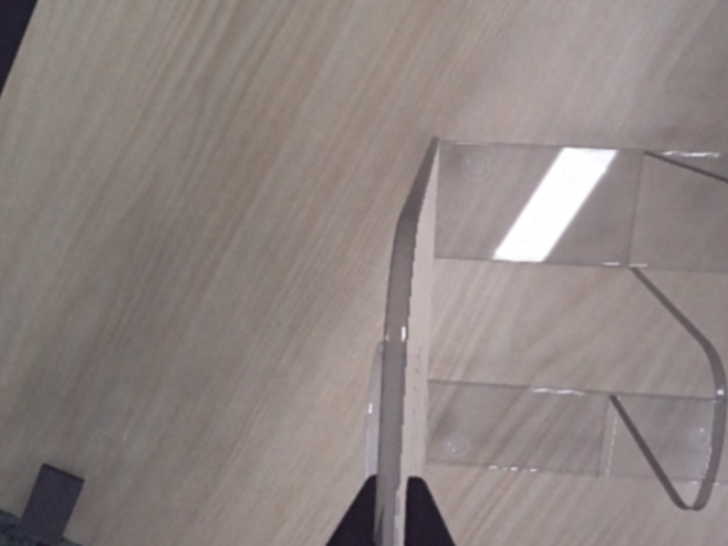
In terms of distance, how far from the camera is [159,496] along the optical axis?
0.283m

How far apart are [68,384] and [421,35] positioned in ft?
0.716

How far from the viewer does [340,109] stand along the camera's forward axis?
224mm

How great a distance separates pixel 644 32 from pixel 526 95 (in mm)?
51

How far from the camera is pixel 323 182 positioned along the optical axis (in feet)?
0.764

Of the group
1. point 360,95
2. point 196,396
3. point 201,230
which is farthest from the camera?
point 196,396

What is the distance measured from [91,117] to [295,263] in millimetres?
101

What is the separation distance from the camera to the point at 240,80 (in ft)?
0.734

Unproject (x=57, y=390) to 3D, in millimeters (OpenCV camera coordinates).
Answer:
(-138, 53, 271)

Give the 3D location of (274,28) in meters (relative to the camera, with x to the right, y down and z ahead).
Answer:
(-0.035, -0.096, 0.217)

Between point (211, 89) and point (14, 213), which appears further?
point (14, 213)

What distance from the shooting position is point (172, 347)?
0.260 metres

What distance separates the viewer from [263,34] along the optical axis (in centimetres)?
21.8

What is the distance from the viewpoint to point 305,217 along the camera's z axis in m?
0.238

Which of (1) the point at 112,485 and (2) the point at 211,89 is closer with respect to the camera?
(2) the point at 211,89

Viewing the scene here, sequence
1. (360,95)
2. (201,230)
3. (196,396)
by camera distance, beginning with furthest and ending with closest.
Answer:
(196,396)
(201,230)
(360,95)

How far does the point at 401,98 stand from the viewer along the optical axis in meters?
0.220

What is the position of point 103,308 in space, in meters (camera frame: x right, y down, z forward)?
(-0.113, 0.015, 0.257)

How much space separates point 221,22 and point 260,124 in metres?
0.041

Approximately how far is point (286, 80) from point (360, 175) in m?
0.047

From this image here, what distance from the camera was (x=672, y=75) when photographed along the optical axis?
0.209m

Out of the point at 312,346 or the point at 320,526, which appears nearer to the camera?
the point at 312,346
